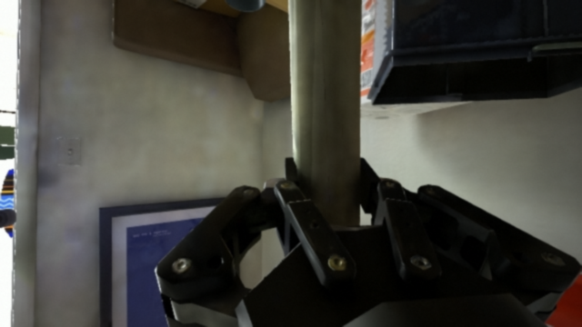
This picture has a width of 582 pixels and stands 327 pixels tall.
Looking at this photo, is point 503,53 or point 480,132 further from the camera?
point 480,132

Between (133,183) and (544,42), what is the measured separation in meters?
1.315

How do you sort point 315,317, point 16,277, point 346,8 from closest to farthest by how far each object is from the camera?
point 315,317
point 346,8
point 16,277

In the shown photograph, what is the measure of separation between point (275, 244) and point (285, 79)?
91.0cm

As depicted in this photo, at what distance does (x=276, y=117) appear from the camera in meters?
1.419

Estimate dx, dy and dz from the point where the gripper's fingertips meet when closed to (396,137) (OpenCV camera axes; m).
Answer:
(0.339, -0.093, 0.669)

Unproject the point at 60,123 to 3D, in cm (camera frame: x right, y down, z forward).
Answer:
(-91.3, -15.7, 96.9)

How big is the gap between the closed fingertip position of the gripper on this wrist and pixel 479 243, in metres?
0.095

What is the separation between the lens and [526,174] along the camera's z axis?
0.582 m

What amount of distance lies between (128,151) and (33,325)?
28.51 inches

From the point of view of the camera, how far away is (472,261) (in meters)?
0.105

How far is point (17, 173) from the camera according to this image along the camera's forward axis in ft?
2.917

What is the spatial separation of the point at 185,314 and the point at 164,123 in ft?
4.225

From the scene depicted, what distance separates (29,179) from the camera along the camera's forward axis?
0.907 meters

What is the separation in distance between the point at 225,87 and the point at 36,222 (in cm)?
99.4

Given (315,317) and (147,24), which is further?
(147,24)

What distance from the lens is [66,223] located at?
38.51 inches

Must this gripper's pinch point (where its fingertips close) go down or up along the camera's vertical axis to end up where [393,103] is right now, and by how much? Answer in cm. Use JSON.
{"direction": "up", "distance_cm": 8.8}

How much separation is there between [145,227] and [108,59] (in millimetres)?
762

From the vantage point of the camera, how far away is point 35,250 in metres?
0.915

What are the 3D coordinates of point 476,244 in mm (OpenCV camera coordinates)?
(81, 36, 107)

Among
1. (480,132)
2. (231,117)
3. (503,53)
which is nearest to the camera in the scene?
(503,53)

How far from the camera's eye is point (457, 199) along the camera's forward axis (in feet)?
0.374

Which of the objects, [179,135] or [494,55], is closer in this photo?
[494,55]

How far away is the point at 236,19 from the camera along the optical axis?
1274 millimetres

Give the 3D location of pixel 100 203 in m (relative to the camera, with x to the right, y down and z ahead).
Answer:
(-0.813, 0.169, 1.044)

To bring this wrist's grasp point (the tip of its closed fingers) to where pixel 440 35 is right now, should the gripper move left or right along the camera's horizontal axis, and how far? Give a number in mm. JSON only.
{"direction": "right", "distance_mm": 102}
